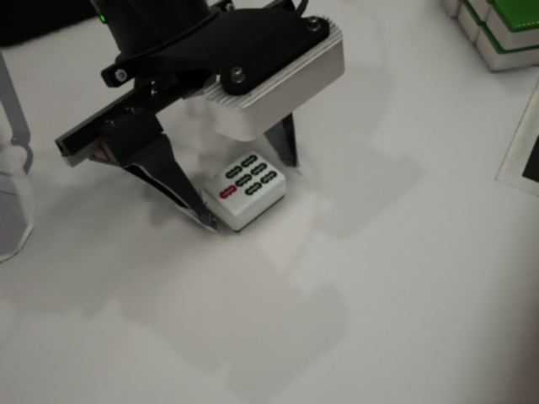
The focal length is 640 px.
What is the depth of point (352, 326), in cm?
36.3
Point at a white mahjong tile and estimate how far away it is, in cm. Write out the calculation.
Pixel: (245, 183)
Edge pixels: (214, 213), (274, 166)
Apparent span = sqrt((274 - 214)^2 + (213 - 166)^2) = 76 px
Actual span: about 4.8 cm
Depth = focal length * actual span / apparent span = 640 * 4.8 / 76 = 40.4 cm
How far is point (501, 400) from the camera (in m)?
0.338
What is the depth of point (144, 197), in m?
0.419
